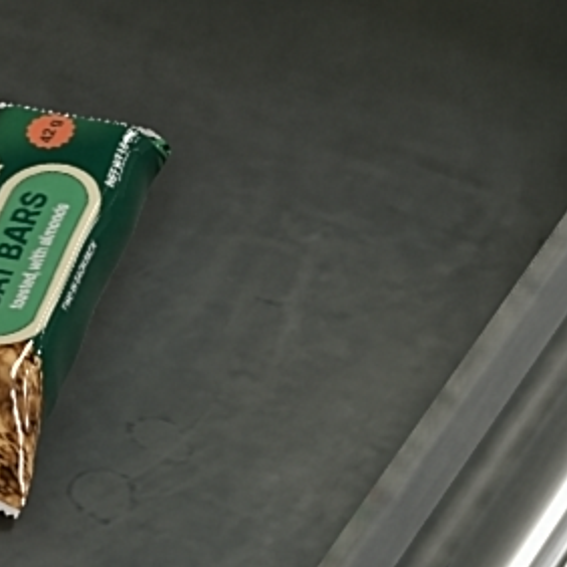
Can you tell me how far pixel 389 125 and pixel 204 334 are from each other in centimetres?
8.2

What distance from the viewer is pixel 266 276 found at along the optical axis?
112.1 cm

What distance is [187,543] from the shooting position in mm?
1054

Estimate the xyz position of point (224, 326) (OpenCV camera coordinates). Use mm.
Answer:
(-14, 11, 1108)

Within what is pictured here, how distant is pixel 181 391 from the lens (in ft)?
3.580

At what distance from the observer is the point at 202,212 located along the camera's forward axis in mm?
1136

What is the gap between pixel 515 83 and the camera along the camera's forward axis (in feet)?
3.725

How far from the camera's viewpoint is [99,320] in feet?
3.636

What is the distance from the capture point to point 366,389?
109.3cm

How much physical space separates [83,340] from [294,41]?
109 millimetres

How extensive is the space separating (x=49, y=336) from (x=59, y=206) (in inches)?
1.71

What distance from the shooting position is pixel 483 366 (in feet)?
3.050

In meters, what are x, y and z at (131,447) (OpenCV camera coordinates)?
(-0.036, 0.039, 1.077)

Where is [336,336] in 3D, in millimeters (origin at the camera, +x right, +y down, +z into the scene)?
(13, 13, 1106)

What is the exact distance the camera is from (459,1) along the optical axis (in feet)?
3.708
